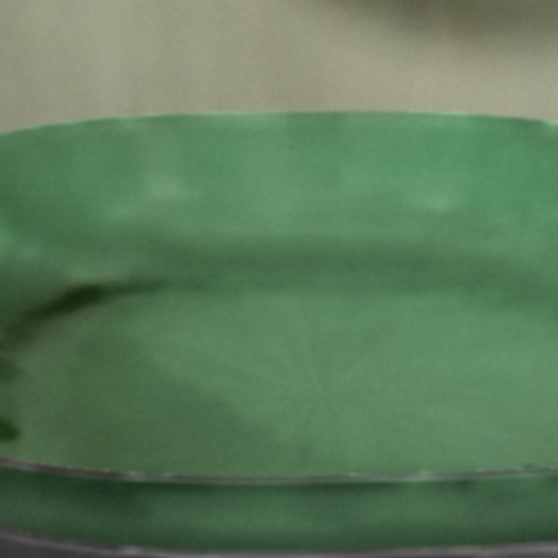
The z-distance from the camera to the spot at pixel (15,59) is 43.4 cm.
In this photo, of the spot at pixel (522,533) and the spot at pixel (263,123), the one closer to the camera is the spot at pixel (522,533).
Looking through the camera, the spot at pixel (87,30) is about 44.3 cm away.
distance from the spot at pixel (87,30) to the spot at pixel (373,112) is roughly 11.7 cm
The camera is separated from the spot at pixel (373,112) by 34.5 cm.
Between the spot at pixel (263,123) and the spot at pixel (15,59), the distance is 10.8 cm.
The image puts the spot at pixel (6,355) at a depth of 30.1 cm.
